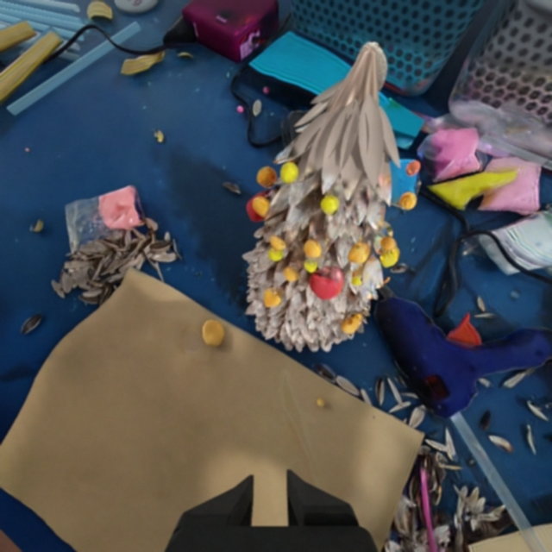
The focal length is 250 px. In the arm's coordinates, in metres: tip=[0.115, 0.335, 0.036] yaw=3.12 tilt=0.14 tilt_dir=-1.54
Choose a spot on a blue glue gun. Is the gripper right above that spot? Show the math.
Blue glue gun: at (446, 387)
Where the gripper would land: (272, 451)
Gap right in the picture: about 0.138 m
Gap up in the picture: about 0.052 m
Picture right, in the arm's axes = (cos(yaw), sin(yaw)) = (cos(3.12), sin(3.12)) = (-1.000, 0.022)
Picture up, in the arm's axes = (-sin(yaw), cos(yaw)) = (-0.022, -1.000)
Move = gap right * picture right + gap up * picture up = 0.138 * (-1.000, 0.022) + 0.052 * (-0.022, -1.000) = (-0.139, -0.049) m
New position = tip + move = (0.115, 0.335) + (-0.139, -0.049) = (-0.024, 0.286) m
Distance to move = sqrt((-0.139)^2 + (-0.049)^2) = 0.147 m
Lined up (within 0.02 m)? 0.147 >= 0.02, so no
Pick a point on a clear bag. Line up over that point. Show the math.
Clear bag: at (112, 209)
Where the gripper would land: (272, 451)
Gap right in the picture: about -0.162 m
Gap up in the picture: about 0.217 m
Picture right, in the arm's axes = (cos(yaw), sin(yaw)) = (cos(3.12), sin(3.12)) = (-1.000, 0.022)
Picture up, in the arm's axes = (-sin(yaw), cos(yaw)) = (-0.022, -1.000)
Move = gap right * picture right + gap up * picture up = -0.162 * (-1.000, 0.022) + 0.217 * (-0.022, -1.000) = (0.157, -0.221) m
New position = tip + move = (0.115, 0.335) + (0.157, -0.221) = (0.272, 0.114) m
Distance to move = sqrt(0.157^2 + (-0.221)^2) = 0.271 m
Lined up before moving (within 0.02 m)? 0.271 >= 0.02, so no
